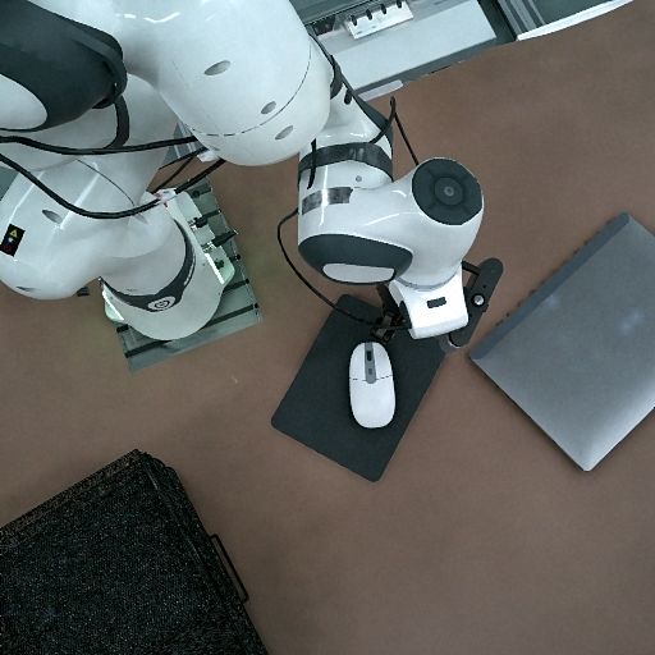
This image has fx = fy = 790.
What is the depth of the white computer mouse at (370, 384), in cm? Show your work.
Physical size ≈ 11.1 cm
Endpoints: (368, 343), (374, 427)
Size in the image = √((374 - 368)² + (427 - 343)²) = 84 px
Depth = focal length × physical size / size in the image = 790 × 11.1 / 84 = 104.4 cm
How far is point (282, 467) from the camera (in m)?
1.033
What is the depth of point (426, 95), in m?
1.181
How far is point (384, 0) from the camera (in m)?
1.638
